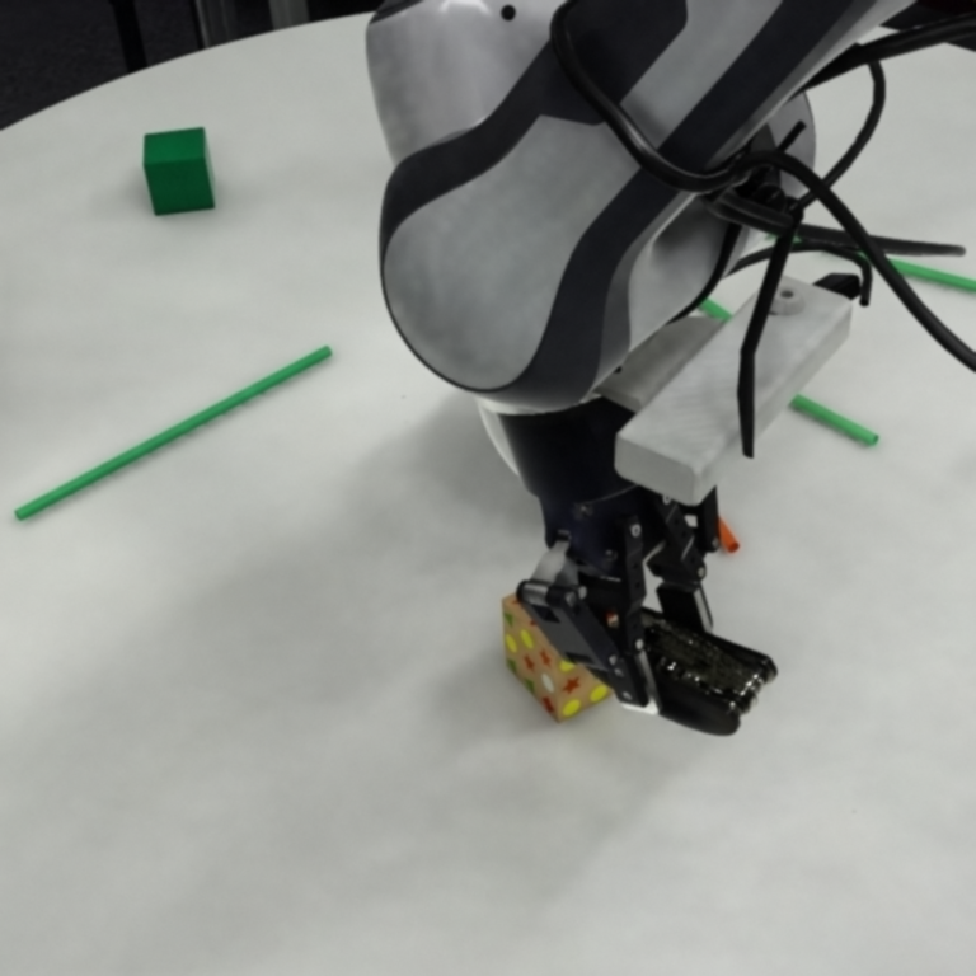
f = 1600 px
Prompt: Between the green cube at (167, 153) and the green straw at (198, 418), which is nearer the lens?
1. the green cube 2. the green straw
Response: 2. the green straw

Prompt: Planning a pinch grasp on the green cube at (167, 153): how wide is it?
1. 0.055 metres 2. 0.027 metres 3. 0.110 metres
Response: 1. 0.055 metres

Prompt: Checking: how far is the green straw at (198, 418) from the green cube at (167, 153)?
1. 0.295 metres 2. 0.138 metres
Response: 1. 0.295 metres

